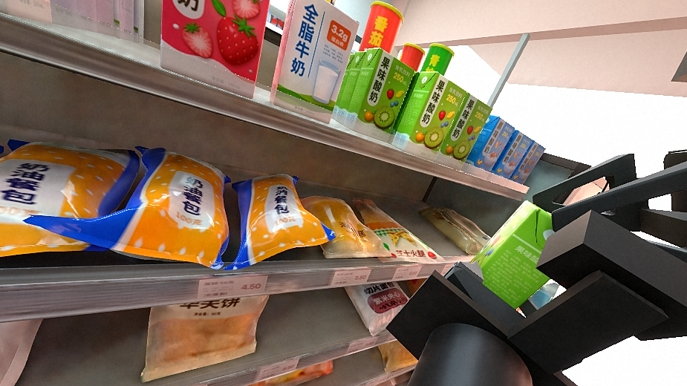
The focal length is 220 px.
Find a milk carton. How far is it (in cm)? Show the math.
Pixel: (299, 72)
Endpoints: (282, 36), (349, 56)
Span in the image = √((349 − 282)² + (56 − 36)²) = 70 px
Physical span ≈ 6.8 cm
Depth = focal length × physical span ÷ span in the image = 220 × 6.8 ÷ 70 = 21.4 cm
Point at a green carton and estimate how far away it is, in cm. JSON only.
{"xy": [354, 73], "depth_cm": 33.4}
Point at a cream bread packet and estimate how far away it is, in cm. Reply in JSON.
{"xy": [180, 183], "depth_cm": 22.8}
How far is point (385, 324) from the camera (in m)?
0.456
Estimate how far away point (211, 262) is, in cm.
21.1
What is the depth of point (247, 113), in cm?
20.5
